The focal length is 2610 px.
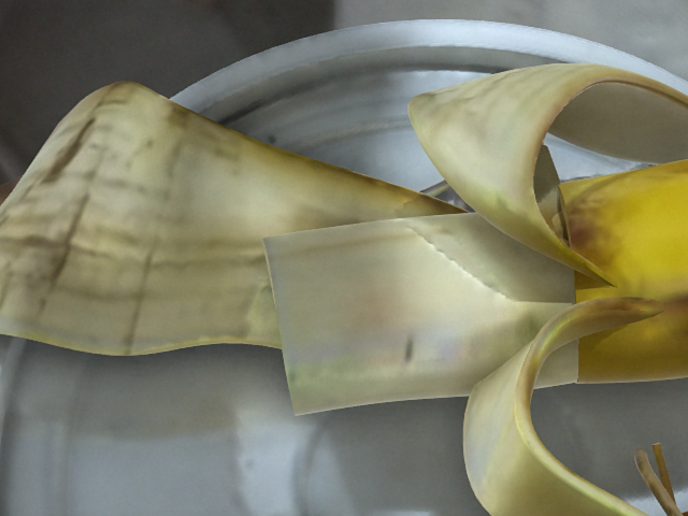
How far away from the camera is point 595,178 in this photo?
469 mm

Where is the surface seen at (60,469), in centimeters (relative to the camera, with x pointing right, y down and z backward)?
(-5.3, 4.0, -48.9)

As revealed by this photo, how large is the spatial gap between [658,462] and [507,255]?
0.049 m

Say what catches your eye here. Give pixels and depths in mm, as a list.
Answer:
- half peeled banana (352, 321): 459 mm

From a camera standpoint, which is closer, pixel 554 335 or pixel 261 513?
pixel 554 335

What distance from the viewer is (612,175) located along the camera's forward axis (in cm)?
46.9

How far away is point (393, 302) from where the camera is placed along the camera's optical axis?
459 mm

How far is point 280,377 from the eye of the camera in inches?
19.53

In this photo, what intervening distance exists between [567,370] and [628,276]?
0.071 feet

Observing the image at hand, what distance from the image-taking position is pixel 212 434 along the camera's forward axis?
49.3 centimetres

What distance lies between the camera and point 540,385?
1.541ft

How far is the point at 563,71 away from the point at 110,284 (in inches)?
3.73

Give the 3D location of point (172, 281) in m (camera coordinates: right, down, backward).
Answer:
(-0.032, 0.004, -0.488)

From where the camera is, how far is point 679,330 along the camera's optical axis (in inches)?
18.07

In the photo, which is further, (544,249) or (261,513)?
(261,513)

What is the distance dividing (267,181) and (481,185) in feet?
0.196

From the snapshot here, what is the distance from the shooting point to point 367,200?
49.1 cm
